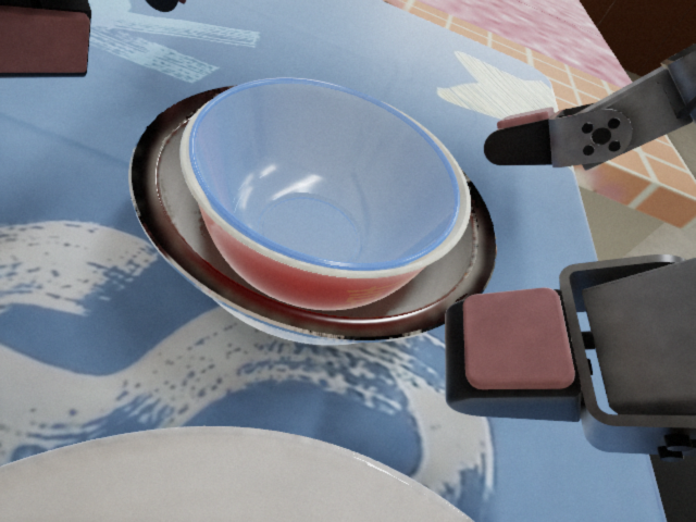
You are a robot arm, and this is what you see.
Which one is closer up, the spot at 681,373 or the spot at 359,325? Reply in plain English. Comparing the spot at 681,373 and the spot at 359,325, the smaller distance from the camera belongs to the spot at 681,373.
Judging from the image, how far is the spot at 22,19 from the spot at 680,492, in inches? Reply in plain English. Going straight from the spot at 22,19 to the spot at 680,492 covers 32.2 inches.
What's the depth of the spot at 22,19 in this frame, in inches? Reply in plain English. By my estimate, the spot at 22,19 is 4.0 inches from the camera.
